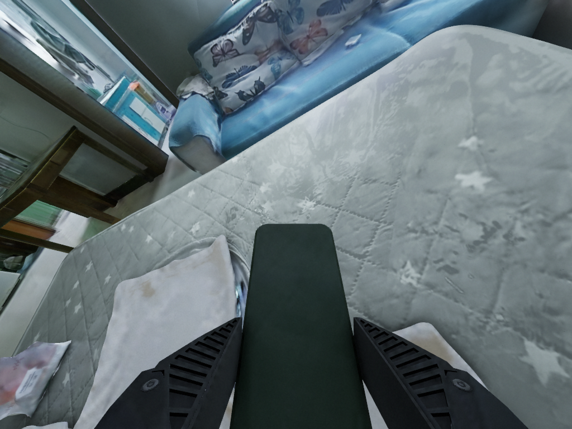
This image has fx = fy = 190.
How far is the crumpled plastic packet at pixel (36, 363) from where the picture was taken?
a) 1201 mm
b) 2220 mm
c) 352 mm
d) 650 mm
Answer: c
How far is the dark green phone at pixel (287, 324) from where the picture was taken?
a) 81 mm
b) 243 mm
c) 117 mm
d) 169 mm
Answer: c
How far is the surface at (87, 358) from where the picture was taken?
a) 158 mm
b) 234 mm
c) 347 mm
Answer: c
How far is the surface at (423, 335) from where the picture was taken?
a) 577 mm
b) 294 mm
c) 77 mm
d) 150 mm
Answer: d
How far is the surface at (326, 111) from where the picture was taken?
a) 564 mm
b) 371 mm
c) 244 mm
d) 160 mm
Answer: b
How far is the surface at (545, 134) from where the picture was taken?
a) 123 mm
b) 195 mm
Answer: b
